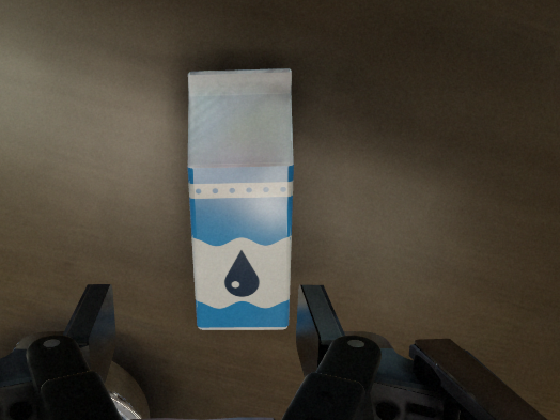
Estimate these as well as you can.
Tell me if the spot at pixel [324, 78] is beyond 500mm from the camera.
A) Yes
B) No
B) No
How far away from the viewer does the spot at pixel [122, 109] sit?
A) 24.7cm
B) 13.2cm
A) 24.7cm
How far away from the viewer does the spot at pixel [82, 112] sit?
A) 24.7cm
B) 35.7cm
A) 24.7cm
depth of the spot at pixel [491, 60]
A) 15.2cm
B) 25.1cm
B) 25.1cm
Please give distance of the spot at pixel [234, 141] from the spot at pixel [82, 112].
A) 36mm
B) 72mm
B) 72mm
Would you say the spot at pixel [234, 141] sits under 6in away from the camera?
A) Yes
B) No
B) No
